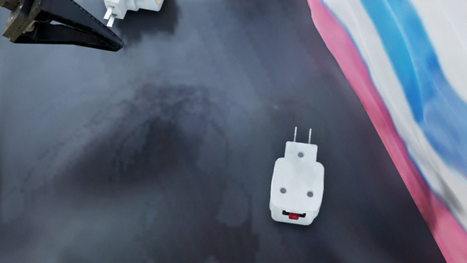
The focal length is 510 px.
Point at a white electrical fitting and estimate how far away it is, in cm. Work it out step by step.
Pixel: (294, 197)
Edge pixels: (292, 223), (303, 143)
Size in pixels = sqrt((303 - 292)^2 + (223 - 143)^2) = 81 px
Actual size ≈ 7.1 cm
Distance from the camera = focal length * actual size / size in pixels = 510 * 7.1 / 81 = 44.7 cm
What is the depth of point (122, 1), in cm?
53.1
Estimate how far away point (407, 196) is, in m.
0.459
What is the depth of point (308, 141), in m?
0.437
